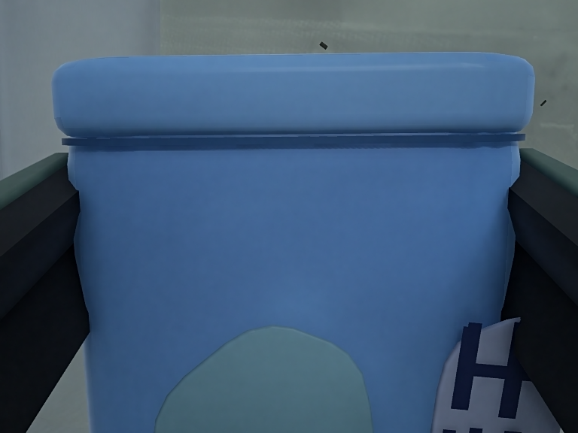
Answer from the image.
Give me the depth of the point at (387, 238).
(A) 45 mm
(B) 70 mm
Answer: B
Give the depth of the point at (560, 301) relative to the camera.
(A) 66 mm
(B) 169 mm
(C) 106 mm
(D) 42 mm
Answer: A
the depth at the point at (308, 370)?
(A) 73 mm
(B) 278 mm
(C) 114 mm
(D) 178 mm
Answer: A
Straight-line distance, the point at (208, 297) to the point at (560, 301)?
(A) 47 mm
(B) 24 mm
Answer: A
What's the z-distance of the point at (59, 180) from the camera?
(A) 55 mm
(B) 79 mm
(C) 113 mm
(D) 38 mm
Answer: B
What is the depth value of the point at (208, 297)?
(A) 72 mm
(B) 51 mm
Answer: A
What's the distance to the point at (114, 191) from the camera position?
(A) 40 mm
(B) 71 mm
(C) 22 mm
(D) 12 mm
Answer: B
